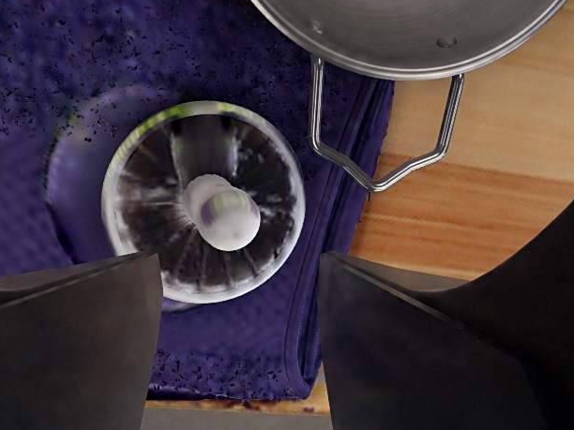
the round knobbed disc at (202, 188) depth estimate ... 14.8cm
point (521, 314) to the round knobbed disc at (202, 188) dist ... 11.4cm
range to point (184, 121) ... 15.1cm
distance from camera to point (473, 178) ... 20.2cm
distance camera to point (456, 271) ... 20.8cm
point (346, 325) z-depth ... 9.4cm
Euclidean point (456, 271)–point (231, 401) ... 7.7cm
